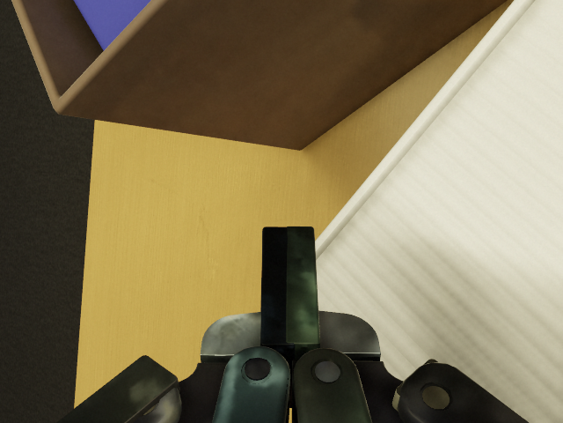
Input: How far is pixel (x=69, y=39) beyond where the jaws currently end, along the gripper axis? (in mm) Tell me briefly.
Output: Roughly 220 millimeters.
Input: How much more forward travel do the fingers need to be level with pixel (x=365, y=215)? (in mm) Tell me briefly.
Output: Estimated 42 millimeters.
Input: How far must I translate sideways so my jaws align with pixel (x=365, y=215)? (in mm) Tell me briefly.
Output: Should be 27 millimeters to the right.
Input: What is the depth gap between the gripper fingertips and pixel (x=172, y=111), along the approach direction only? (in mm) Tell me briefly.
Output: Approx. 211 millimeters.
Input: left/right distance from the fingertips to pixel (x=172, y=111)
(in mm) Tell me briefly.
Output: Roughly 71 millimeters to the left for pixel (x=172, y=111).
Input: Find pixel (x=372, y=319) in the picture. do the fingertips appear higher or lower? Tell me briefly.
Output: In the picture, the fingertips appear higher than pixel (x=372, y=319).
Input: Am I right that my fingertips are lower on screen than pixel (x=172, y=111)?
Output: Yes.
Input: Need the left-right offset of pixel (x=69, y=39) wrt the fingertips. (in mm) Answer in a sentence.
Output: I'd say 130 millimeters to the left.
